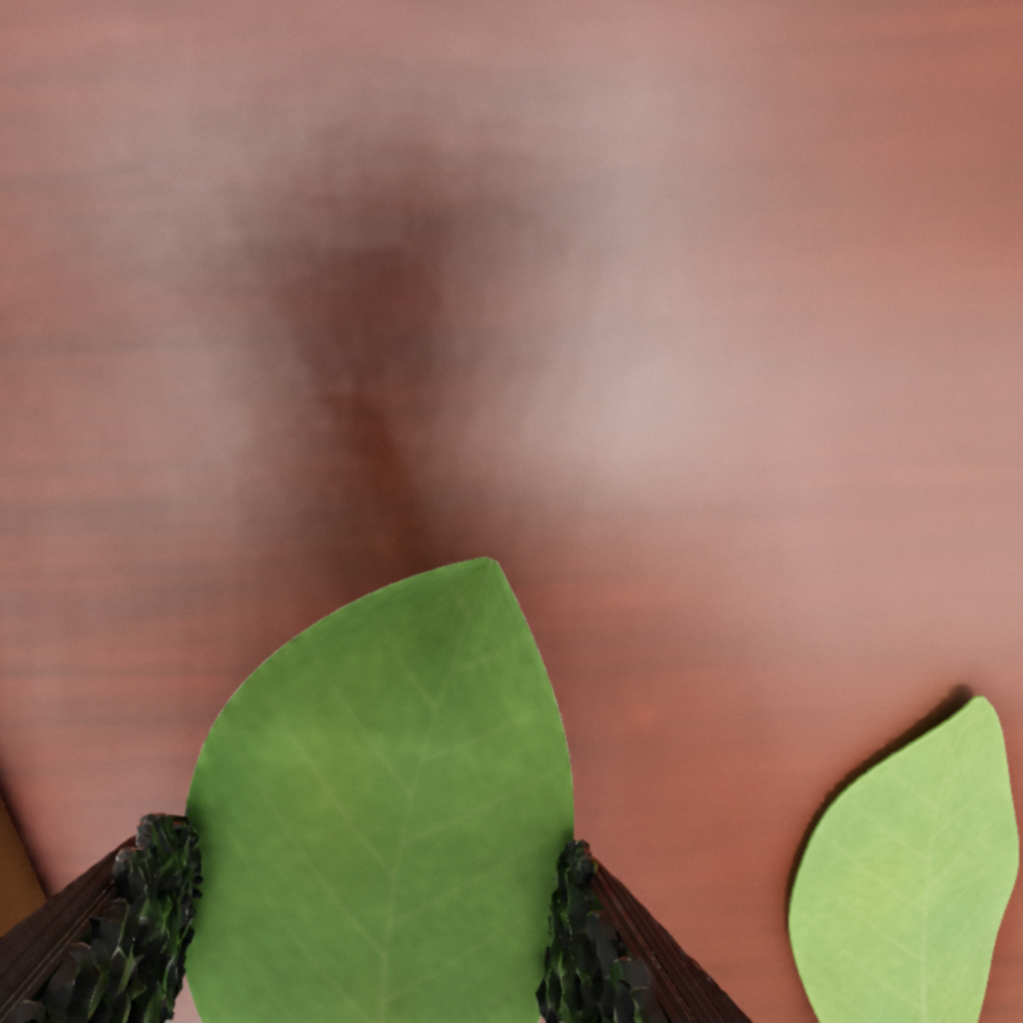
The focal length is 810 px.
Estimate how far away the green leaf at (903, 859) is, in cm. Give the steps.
Real size ≈ 4.1 cm
Opposite edges: (801, 859), (1019, 859)
Apparent size = 1019 − 801 = 218 px
Depth = focal length × real size / apparent size = 810 × 4.1 / 218 = 15.2 cm
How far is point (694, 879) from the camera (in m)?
0.161
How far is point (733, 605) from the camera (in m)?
0.145
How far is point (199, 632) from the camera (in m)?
0.147
